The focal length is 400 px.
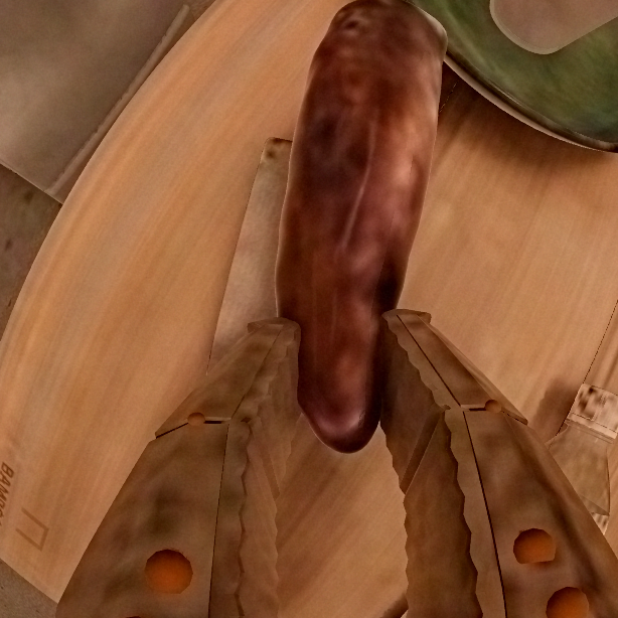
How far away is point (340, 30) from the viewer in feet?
0.302

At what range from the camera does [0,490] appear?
0.181m

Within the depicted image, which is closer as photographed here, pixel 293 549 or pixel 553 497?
pixel 553 497

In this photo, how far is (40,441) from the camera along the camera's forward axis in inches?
7.13

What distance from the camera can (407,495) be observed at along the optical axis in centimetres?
9.0

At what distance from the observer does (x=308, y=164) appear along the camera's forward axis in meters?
0.094

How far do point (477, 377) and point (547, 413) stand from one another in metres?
0.152

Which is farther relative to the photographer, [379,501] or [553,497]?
[379,501]

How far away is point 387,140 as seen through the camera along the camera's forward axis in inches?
3.51

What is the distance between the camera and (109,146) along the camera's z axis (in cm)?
18.0

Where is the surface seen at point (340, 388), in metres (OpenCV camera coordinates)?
(0.008, 0.020, 0.097)

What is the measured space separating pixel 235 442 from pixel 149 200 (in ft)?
0.508

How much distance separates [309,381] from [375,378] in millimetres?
18

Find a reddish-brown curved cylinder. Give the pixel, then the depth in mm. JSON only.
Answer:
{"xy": [351, 243], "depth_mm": 91}

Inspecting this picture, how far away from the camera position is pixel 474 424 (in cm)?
6.4

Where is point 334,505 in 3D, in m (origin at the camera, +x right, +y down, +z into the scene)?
(0.012, 0.100, 0.185)

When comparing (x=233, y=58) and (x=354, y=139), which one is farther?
(x=233, y=58)

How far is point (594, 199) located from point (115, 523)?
259 millimetres
